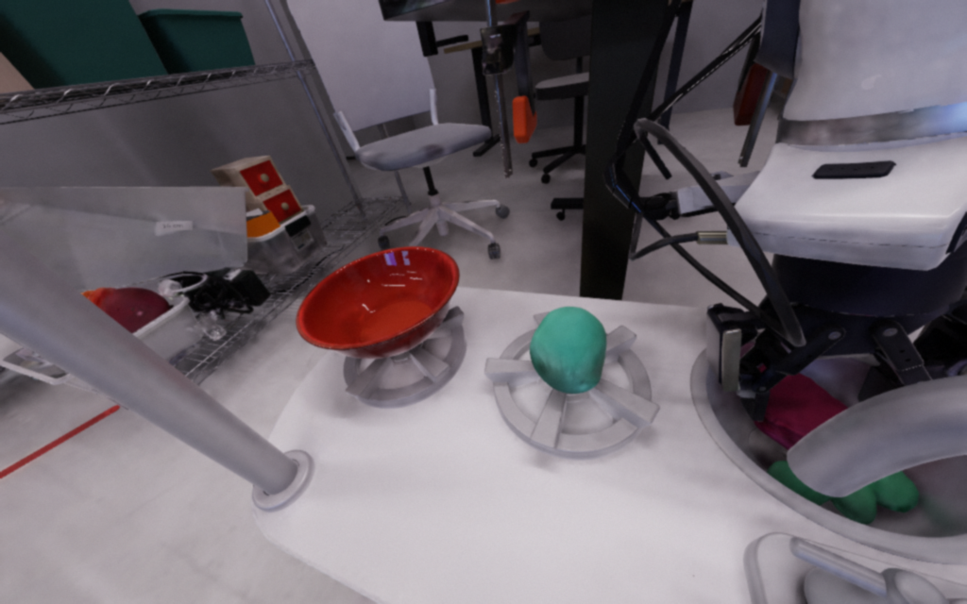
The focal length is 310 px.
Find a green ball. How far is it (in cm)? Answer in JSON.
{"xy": [559, 359], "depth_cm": 21.3}
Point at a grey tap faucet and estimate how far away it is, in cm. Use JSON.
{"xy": [865, 428], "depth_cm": 9.7}
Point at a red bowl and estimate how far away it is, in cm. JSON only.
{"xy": [407, 301], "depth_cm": 36.2}
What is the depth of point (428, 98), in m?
1.372
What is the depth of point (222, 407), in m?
0.192
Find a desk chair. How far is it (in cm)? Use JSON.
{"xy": [393, 73], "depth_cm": 128.7}
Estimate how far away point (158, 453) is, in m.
0.816
